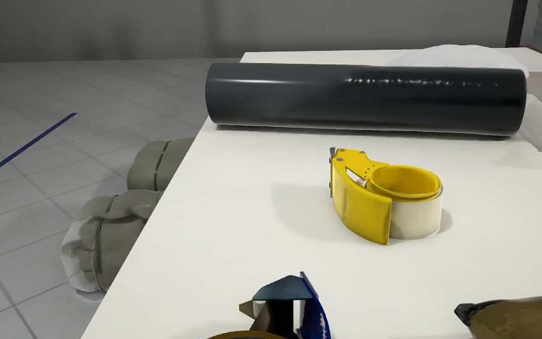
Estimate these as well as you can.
farther item, the black stretch film roll at 236,98 vs the clear tape roll at 408,228 ... the black stretch film roll
farther item, pixel 229,327 vs the yellow tape dispenser at 376,214 ... the yellow tape dispenser at 376,214
farther item, pixel 432,252 vs pixel 230,118 ... pixel 230,118
farther item, pixel 285,243 vs pixel 509,287 ... pixel 285,243
distance camera to pixel 433,320 ... 16 in
depth to pixel 349,307 ... 16 in
straight-line distance the clear tape roll at 408,228 to pixel 230,118 ... 17 in
